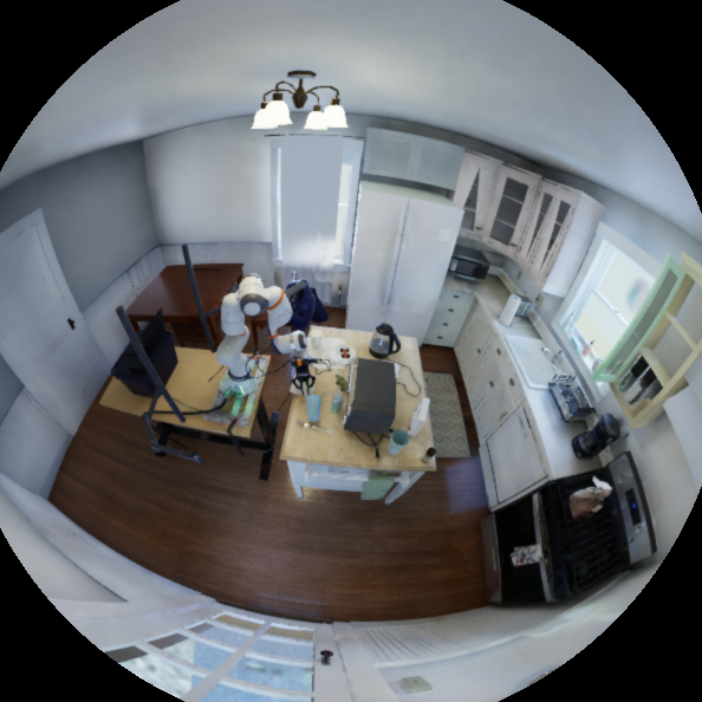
Estimate depth: the black toaster oven seen at 371,400. (Unit: metres) Tell me briefly. Depth: 1.26 metres.
I want the depth gap: how far behind the green towel seen at 379,482 is the spot at pixel 225,540? (Unit: metres) Tell me briefly. 0.23 metres, approximately.
I'd like to know the distance between the black toaster oven seen at 371,400 and the glass electric kettle seen at 381,343. (Unit: metres) Tell me briefly. It's about 0.50 metres.
Give an estimate of the distance between the spot at pixel 306,573 and the dish rack seen at 558,396. (Unit: metres) Tell me briefly. Looks like 2.24 metres.
How much larger is the depth of the glass electric kettle seen at 381,343 than that of the spot at pixel 391,467? (Unit: metres) Tell me briefly. Depth difference is 0.43 metres.
the dish rack seen at 558,396 further than 3 metres from cam
Return a boolean. false
